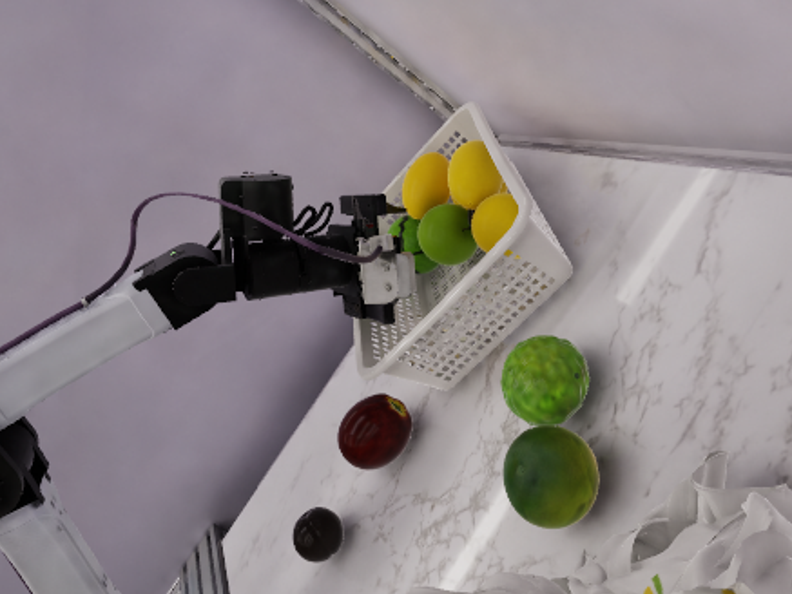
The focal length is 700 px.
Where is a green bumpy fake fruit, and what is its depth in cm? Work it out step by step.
Position in the image: (551, 397)
Opposite edges: (500, 381), (588, 381)
Size in the image = 588 - 500 = 88 px
Real size ~ 7.2 cm
Distance from the camera = focal length * real size / size in the image = 700 * 7.2 / 88 = 57.3 cm
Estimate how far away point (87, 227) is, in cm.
94.3
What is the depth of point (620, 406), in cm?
56.1
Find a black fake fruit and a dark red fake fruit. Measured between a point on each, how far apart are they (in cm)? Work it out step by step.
Black fake fruit: pixel (319, 544), depth ~ 73.3 cm
Dark red fake fruit: pixel (374, 440), depth ~ 73.2 cm
Difference in the image plane ~ 12.2 cm
Depth difference = 73.3 - 73.2 = 0.1 cm
Total distance = sqrt(difference in the image plane**2 + depth difference**2) = sqrt(12.2**2 + 0.1**2) = 12.2 cm
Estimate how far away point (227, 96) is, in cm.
97.3
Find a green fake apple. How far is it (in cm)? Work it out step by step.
Position in the image: (448, 243)
Opposite edges: (437, 206), (455, 266)
Size in the image = sqrt((455 - 437)**2 + (266 - 206)**2) = 63 px
Real size ~ 7.7 cm
Distance from the camera = focal length * real size / size in the image = 700 * 7.7 / 63 = 85.6 cm
